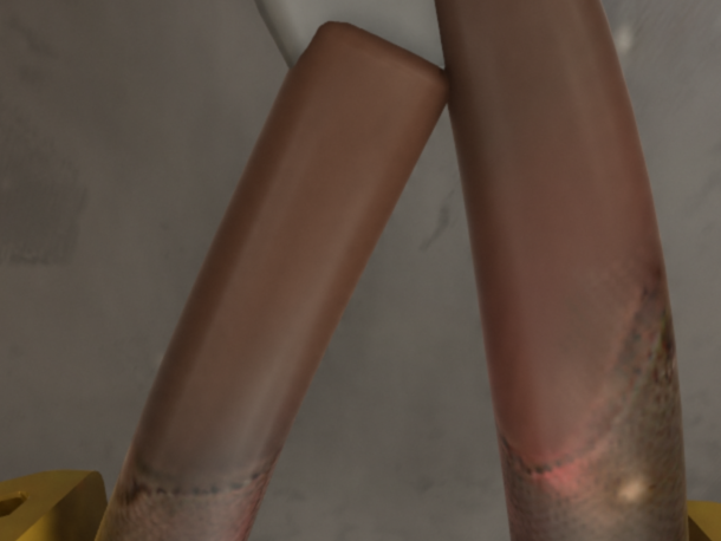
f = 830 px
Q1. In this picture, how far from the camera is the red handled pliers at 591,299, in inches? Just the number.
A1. 2.3

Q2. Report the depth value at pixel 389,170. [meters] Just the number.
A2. 0.056

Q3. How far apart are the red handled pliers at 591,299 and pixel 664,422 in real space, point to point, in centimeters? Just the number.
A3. 1.3

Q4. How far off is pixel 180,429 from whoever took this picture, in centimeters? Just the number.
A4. 6.4

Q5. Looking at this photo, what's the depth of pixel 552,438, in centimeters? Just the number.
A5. 6.3

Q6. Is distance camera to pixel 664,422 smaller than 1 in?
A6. Nope

